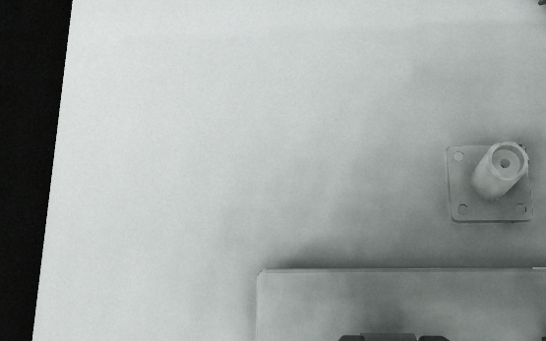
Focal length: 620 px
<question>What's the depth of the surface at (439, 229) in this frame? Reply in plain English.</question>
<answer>The camera sees the surface at (439, 229) at a depth of 13.6 centimetres.</answer>
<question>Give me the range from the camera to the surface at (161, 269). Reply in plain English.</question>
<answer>The depth of the surface at (161, 269) is 13.9 centimetres.</answer>
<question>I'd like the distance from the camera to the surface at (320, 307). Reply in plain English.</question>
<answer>Measured from the camera, the surface at (320, 307) is 12.6 centimetres away.</answer>
